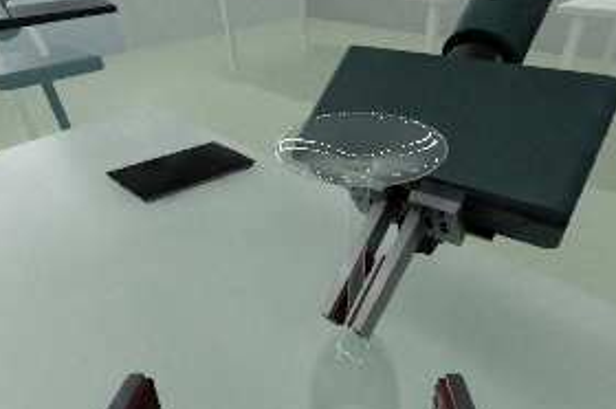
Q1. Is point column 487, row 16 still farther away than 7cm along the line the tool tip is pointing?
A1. yes

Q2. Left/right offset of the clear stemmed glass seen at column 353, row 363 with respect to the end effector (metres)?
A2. 0.022 to the right

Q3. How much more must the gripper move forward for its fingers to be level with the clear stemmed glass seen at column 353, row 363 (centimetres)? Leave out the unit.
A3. 6.8

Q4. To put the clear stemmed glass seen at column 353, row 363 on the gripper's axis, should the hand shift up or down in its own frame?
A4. down

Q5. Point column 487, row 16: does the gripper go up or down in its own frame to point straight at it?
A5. up

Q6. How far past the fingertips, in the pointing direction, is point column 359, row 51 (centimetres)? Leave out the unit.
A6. 18.5

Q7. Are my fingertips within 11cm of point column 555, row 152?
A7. no

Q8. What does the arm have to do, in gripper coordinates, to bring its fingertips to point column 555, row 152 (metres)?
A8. 0.111 to the right; 0.051 up; 0.090 forward

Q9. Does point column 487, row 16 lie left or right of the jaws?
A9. right

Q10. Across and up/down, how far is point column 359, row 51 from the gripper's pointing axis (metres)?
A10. 0.028 to the right; 0.085 up

